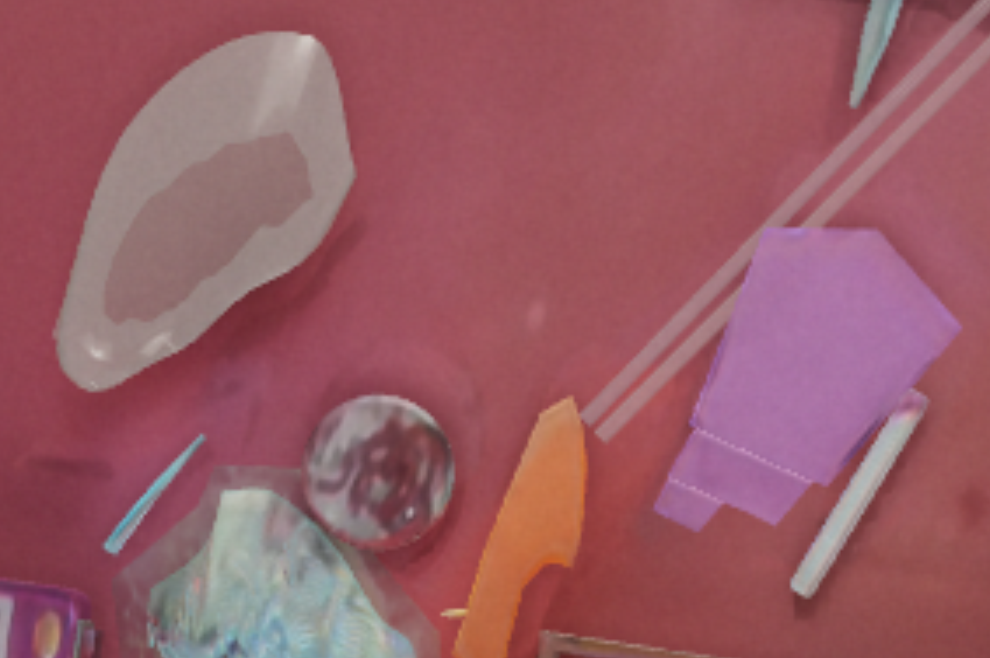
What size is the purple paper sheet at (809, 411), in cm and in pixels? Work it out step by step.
Actual span ≈ 14.1 cm
Opposite edges: (766, 521), (881, 231)
Span in pixels = √((881 - 766)² + (521 - 231)²) = 312 px
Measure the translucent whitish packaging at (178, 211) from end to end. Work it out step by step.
Actual span ≈ 15.2 cm
Opposite edges: (66, 293), (338, 95)
Span in pixels = √((338 - 66)² + (293 - 95)²) = 336 px
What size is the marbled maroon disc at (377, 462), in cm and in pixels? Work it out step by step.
Actual span ≈ 6.9 cm
Opposite edges: (377, 395), (377, 548)
Span in pixels = 548 - 395 = 153 px
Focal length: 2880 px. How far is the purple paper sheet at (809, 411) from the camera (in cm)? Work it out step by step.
Distance = focal length · actual span / span in pixels = 2880 · 14.1 / 312 = 130.2 cm
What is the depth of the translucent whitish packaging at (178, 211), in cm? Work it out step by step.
Distance = focal length · actual span / span in pixels = 2880 · 15.2 / 336 = 130.3 cm
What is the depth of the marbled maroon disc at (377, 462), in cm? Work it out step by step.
Distance = focal length · actual span / span in pixels = 2880 · 6.9 / 153 = 129.9 cm
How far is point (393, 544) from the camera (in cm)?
129.0
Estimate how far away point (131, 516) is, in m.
1.30
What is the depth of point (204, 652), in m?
1.28
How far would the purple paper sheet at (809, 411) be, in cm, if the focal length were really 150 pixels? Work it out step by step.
Distance = focal length · actual span / span in pixels = 150 · 14.1 / 312 = 6.8 cm
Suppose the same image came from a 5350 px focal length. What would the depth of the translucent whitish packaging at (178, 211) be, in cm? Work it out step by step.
Distance = focal length · actual span / span in pixels = 5350 · 15.2 / 336 = 242.0 cm
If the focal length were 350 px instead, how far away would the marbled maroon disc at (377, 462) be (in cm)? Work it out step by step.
Distance = focal length · actual span / span in pixels = 350 · 6.9 / 153 = 15.8 cm
